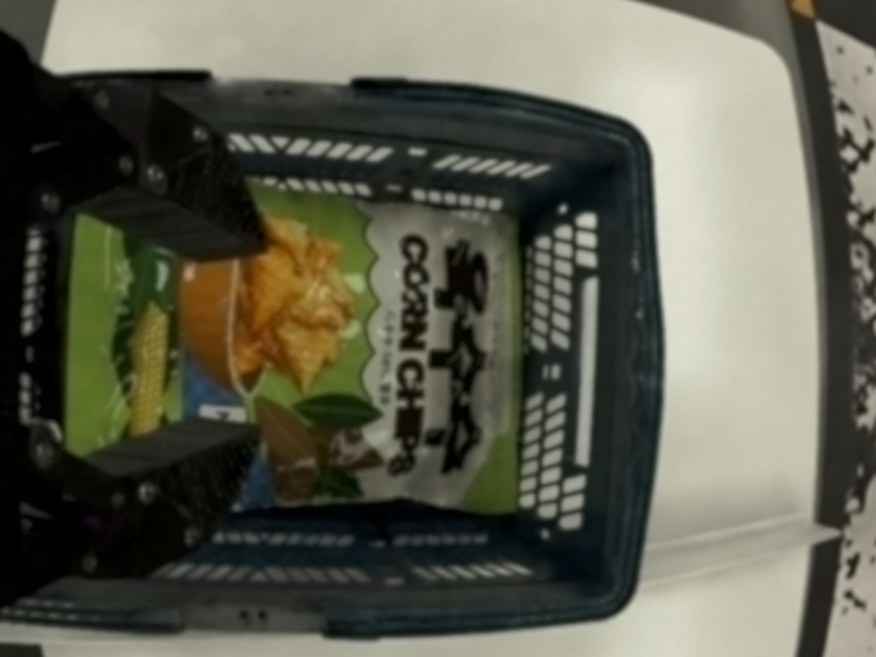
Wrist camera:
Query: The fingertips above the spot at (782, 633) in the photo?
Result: Yes
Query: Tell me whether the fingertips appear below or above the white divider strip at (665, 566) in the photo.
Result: Above
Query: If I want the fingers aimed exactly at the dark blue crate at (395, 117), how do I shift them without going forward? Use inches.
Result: 1.9 in to the right / 3.3 in up
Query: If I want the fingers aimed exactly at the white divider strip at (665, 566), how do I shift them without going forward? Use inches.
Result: 7.7 in to the right / 5.7 in down
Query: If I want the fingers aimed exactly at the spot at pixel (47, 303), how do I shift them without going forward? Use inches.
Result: 7.0 in to the left / 1.1 in up
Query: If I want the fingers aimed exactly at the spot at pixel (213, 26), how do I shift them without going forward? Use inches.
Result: 3.9 in to the left / 8.5 in up
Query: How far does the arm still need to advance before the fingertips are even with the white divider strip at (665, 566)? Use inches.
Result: Approximately 8.4 in
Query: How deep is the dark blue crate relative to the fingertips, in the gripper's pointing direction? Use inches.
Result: Approximately 1.2 in
